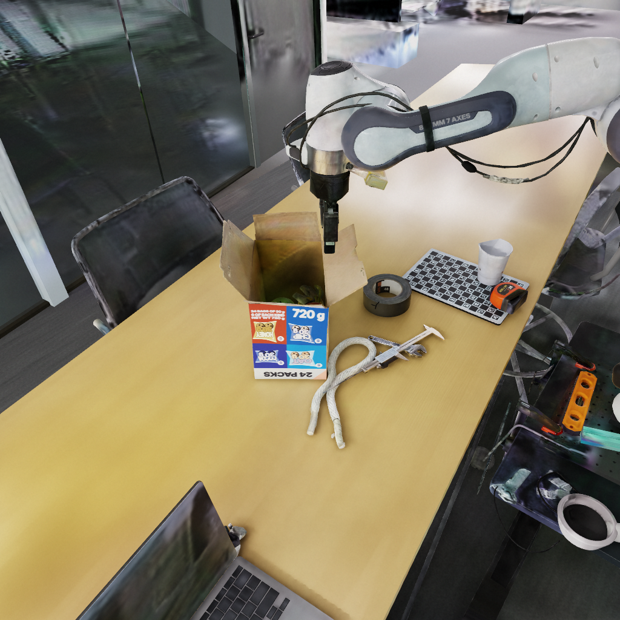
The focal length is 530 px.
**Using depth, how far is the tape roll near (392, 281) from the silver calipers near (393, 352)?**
Roughly 0.24 m in a straight line.

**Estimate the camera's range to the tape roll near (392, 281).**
About 1.42 m from the camera.

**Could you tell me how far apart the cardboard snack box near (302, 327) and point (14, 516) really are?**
Approximately 0.66 m.

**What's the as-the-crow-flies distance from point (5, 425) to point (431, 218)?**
roughly 1.32 m

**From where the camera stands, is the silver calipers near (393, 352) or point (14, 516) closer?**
That would be point (14, 516).

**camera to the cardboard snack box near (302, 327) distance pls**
The depth is 1.12 m.

